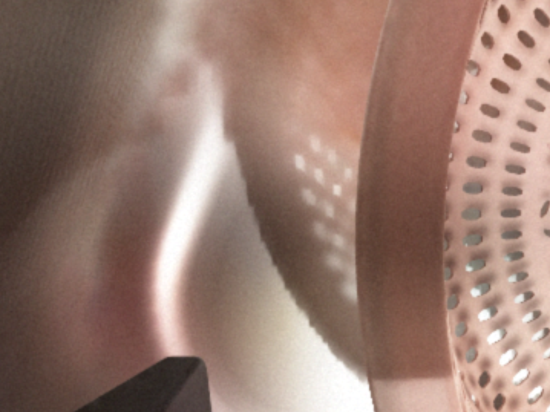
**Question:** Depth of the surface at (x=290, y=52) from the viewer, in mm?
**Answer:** Estimated at 207 millimetres.

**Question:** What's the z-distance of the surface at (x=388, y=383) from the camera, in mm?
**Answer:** The surface at (x=388, y=383) sits about 102 millimetres away.

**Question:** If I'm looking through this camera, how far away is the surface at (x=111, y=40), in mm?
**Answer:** About 169 millimetres.

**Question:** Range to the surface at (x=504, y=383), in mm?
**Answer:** It's about 197 millimetres away.

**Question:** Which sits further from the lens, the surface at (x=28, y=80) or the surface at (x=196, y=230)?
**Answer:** That's the surface at (x=196, y=230).

